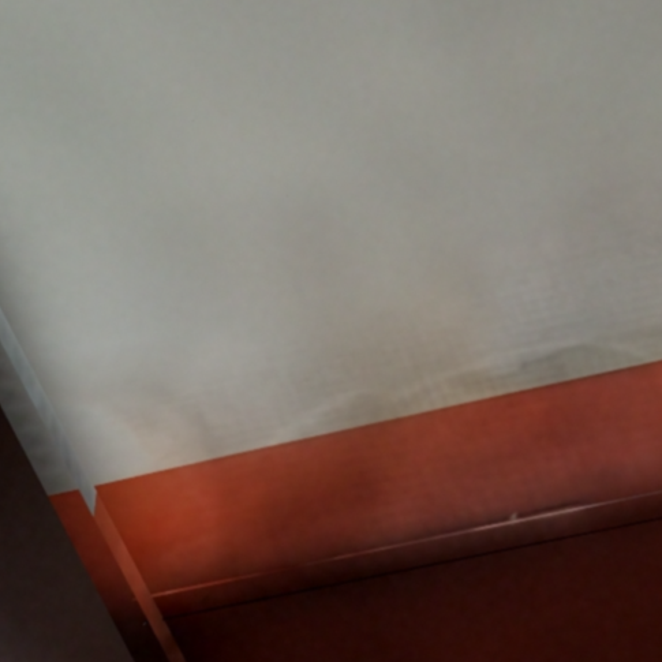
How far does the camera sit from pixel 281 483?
3.888 metres

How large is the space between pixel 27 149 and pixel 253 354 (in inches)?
13.95

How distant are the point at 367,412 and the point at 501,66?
0.492m

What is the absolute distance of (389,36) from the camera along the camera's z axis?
11.383 feet

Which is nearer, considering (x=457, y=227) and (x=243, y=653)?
(x=457, y=227)

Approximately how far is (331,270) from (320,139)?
17.5cm

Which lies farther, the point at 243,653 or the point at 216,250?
the point at 243,653

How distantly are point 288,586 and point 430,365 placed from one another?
377mm

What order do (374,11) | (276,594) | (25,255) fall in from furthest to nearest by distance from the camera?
(276,594), (25,255), (374,11)

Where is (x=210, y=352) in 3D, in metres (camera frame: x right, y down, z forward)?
(-0.128, 0.023, 3.759)

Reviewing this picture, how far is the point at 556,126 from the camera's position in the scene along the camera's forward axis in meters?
3.539

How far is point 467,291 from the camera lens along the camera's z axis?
369.1 cm

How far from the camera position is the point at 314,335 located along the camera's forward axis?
12.264ft

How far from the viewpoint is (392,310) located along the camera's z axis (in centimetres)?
371.2

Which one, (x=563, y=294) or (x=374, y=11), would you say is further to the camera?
(x=563, y=294)

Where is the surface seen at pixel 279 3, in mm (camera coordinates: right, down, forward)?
(-50, -319, 3447)

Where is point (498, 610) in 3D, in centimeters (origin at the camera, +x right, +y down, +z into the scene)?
(19.1, 31.8, 401.4)

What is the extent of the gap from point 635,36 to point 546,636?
0.864m

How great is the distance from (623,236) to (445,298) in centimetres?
20.1

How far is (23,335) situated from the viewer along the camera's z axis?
3.749 meters

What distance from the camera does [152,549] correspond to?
156.01 inches

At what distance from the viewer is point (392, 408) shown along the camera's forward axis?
3807mm

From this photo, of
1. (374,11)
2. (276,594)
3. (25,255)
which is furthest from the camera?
(276,594)
